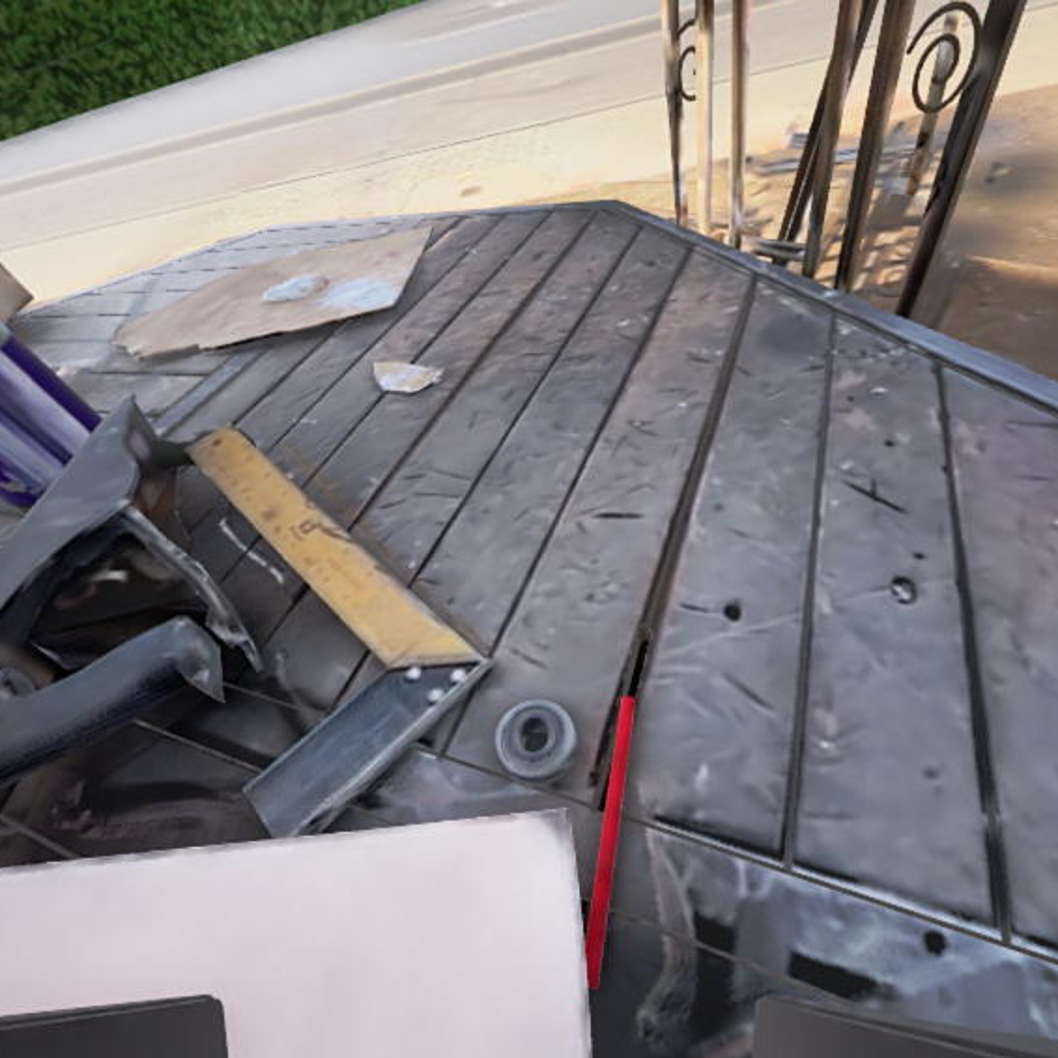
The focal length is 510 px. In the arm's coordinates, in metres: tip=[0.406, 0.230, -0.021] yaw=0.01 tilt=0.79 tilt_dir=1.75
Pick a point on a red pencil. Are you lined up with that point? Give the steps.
Red pencil: at (617, 765)
Spot straight below the gripper: (569, 1006)
Offset right in the image ≈ 0.009 m
Offset up in the image ≈ 0.083 m
Image right, in the arm's axes = (cos(yaw), sin(yaw)) = (cos(0.01), sin(0.01)) = (1.000, 0.010)
Image up, in the arm's axes = (-sin(yaw), cos(yaw)) = (-0.010, 1.000)
Move = offset right × image right + offset up × image up = 0.009 × (1.000, 0.010) + 0.083 × (-0.010, 1.000) = (0.008, 0.083) m
Target = tip + move = (0.406, 0.230) + (0.008, 0.083) = (0.414, 0.313) m
Length of the move = √(0.008² + 0.083²) = 0.083 m
Lined up (within 0.02 m)? 0.083 ≥ 0.02, so no
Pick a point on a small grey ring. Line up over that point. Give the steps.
Small grey ring: at (557, 743)
Spot straight below the gripper: (569, 1006)
Offset right in the image ≈ -0.018 m
Offset up in the image ≈ 0.094 m
Image right, in the arm's axes = (cos(yaw), sin(yaw)) = (cos(0.01), sin(0.01)) = (1.000, 0.010)
Image up, in the arm's axes = (-sin(yaw), cos(yaw)) = (-0.010, 1.000)
Move = offset right × image right + offset up × image up = -0.018 × (1.000, 0.010) + 0.094 × (-0.010, 1.000) = (-0.019, 0.094) m
Target = tip + move = (0.406, 0.230) + (-0.019, 0.094) = (0.387, 0.324) m
Length of the move = √((-0.019)² + 0.094²) = 0.096 m
Already lined up (within 0.02 m)? 0.096 ≥ 0.02, so no
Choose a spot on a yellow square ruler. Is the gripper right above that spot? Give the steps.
Yellow square ruler: at (425, 685)
Spot straight below the gripper: (569, 1006)
Offset right in the image ≈ -0.088 m
Offset up in the image ≈ 0.128 m
Image right, in the arm's axes = (cos(yaw), sin(yaw)) = (cos(0.01), sin(0.01)) = (1.000, 0.010)
Image up, in the arm's axes = (-sin(yaw), cos(yaw)) = (-0.010, 1.000)
Move = offset right × image right + offset up × image up = -0.088 × (1.000, 0.010) + 0.128 × (-0.010, 1.000) = (-0.089, 0.127) m
Target = tip + move = (0.406, 0.230) + (-0.089, 0.127) = (0.317, 0.357) m
Length of the move = √((-0.089)² + 0.127²) = 0.155 m
Lined up (within 0.02 m)? 0.155 ≥ 0.02, so no
